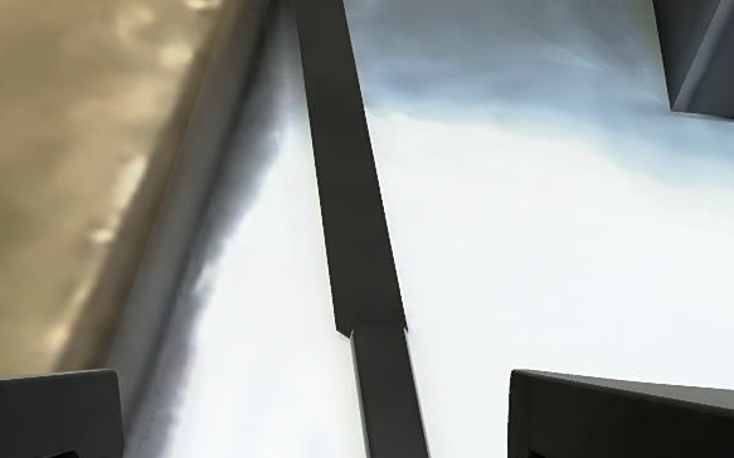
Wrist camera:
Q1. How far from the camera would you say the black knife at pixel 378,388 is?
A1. ~21.1cm

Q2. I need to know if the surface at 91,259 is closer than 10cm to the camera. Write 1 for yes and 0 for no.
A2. 0

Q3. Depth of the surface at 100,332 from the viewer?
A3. ~19.2cm

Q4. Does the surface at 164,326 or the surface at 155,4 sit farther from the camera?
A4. the surface at 155,4

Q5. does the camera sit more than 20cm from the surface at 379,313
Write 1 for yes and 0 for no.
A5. 1

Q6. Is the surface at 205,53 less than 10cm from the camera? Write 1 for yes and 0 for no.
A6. 0

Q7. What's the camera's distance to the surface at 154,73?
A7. ~25.7cm

